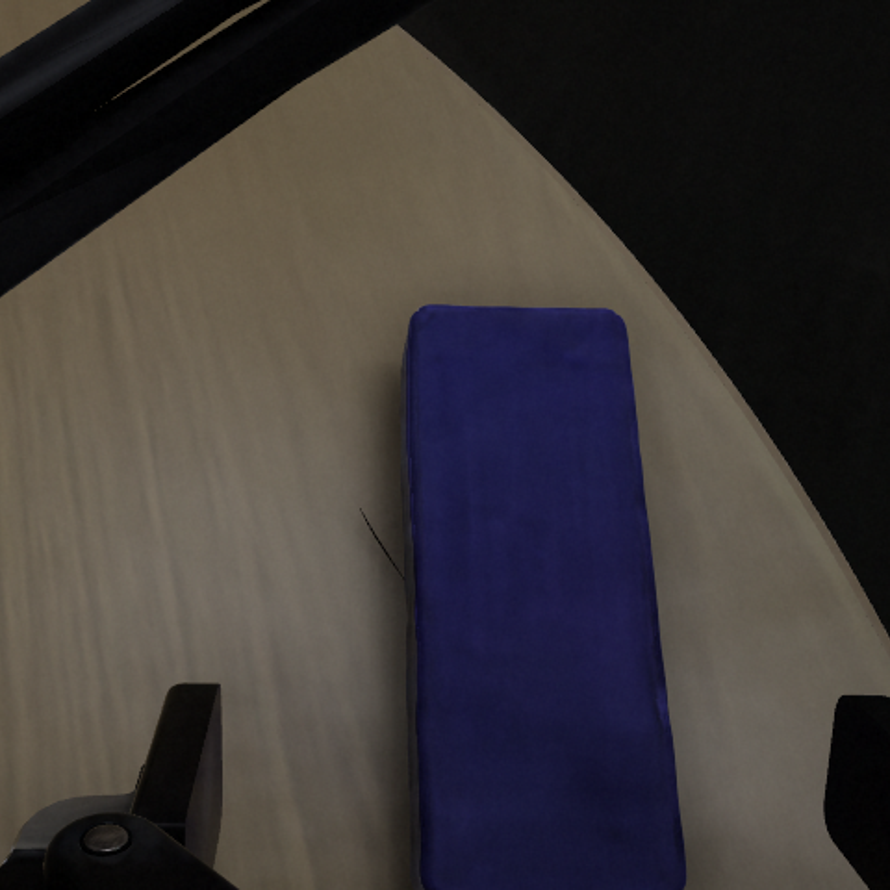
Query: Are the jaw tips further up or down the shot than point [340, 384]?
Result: The jaw tips are further down in the shot.
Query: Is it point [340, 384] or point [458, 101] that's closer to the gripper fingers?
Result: Point [340, 384] is nearer.
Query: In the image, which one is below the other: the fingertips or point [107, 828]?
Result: In the image, point [107, 828] is below the fingertips.
